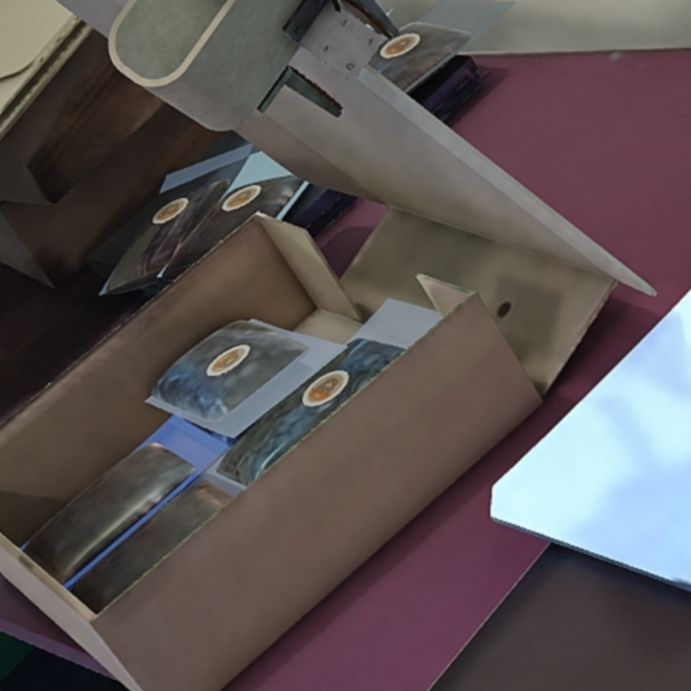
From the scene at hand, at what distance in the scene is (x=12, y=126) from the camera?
5.947ft

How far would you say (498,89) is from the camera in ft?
5.926

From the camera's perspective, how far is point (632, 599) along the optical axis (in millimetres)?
1144

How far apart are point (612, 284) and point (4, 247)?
0.772 m

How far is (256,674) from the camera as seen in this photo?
1326mm

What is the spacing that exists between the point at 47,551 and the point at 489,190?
16.06 inches

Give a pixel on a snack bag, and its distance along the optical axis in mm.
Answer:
(211, 389), 1528 mm

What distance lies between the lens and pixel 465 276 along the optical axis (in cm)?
153.6

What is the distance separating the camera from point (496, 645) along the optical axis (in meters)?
1.171

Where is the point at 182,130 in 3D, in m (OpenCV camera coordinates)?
(-0.144, -0.191, 1.984)

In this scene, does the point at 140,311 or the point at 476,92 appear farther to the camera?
the point at 476,92

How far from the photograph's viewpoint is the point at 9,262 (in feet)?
6.708

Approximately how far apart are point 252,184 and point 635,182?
36.6 centimetres

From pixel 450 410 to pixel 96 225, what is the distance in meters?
0.678

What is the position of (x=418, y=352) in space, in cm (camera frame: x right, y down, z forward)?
(4.4, 0.4, 134.3)

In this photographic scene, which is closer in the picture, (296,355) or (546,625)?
(546,625)

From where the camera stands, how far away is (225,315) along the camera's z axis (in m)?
1.623

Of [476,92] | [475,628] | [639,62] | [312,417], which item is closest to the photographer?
[475,628]
